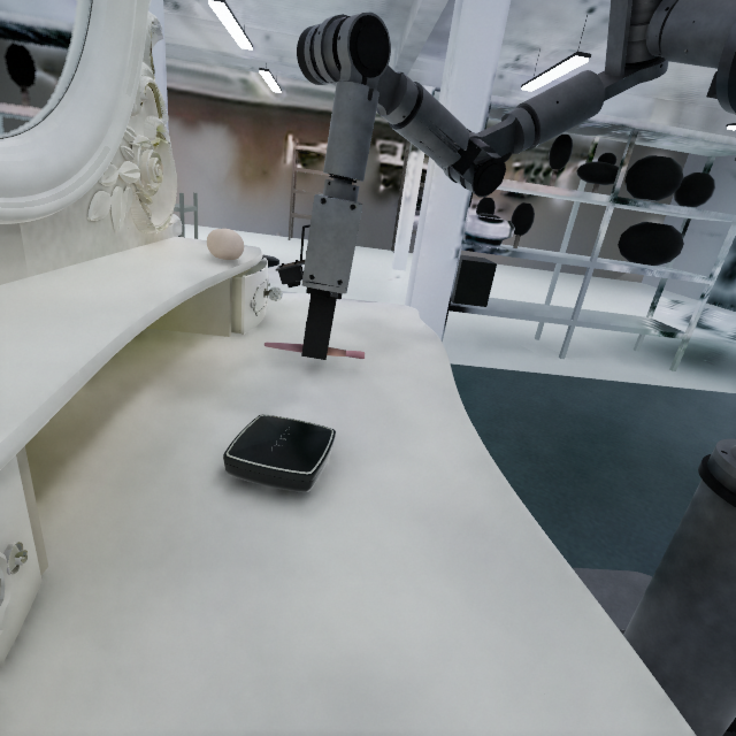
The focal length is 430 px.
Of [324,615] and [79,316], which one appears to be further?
[79,316]

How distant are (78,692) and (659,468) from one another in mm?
2246

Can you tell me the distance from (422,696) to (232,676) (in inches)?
3.21

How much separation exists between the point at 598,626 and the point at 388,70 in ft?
1.695

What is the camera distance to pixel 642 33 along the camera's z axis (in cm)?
61.1

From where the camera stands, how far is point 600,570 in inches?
33.41

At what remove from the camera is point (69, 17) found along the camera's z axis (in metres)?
0.398

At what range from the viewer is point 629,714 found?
0.620 ft

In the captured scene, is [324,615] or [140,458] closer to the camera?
[324,615]

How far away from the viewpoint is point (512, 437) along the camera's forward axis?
1984mm

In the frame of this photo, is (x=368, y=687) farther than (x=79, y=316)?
No

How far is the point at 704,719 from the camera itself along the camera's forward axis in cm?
50.5

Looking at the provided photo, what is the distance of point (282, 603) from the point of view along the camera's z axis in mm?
217

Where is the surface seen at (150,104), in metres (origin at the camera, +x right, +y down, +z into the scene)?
(-0.274, -0.332, 0.540)

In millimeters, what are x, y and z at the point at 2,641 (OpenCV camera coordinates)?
(-147, 110, 173)

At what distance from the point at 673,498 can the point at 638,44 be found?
1.665m

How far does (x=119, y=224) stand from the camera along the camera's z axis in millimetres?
488
